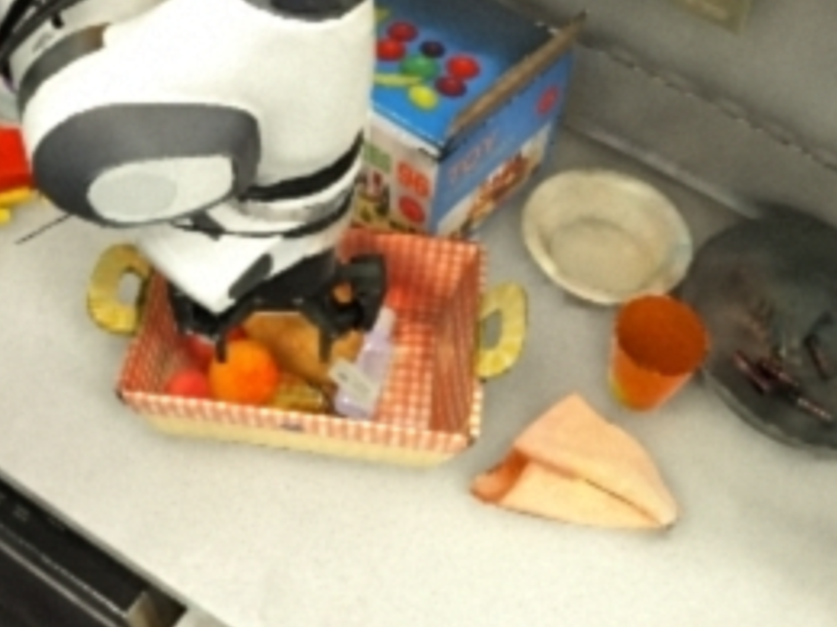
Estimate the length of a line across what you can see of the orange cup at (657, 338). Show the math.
True span ≈ 9.1 cm
Endpoints: (611, 385), (688, 308)
Apparent span = √((688 - 611)² + (385 - 308)²) = 109 px
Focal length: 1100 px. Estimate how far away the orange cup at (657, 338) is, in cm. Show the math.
Distance = focal length × true span / apparent span = 1100 × 9.1 / 109 = 91.8 cm
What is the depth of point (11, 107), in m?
1.084
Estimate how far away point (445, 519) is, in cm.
85.4
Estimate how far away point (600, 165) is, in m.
1.037
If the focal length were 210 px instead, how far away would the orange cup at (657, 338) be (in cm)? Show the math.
Distance = focal length × true span / apparent span = 210 × 9.1 / 109 = 17.5 cm
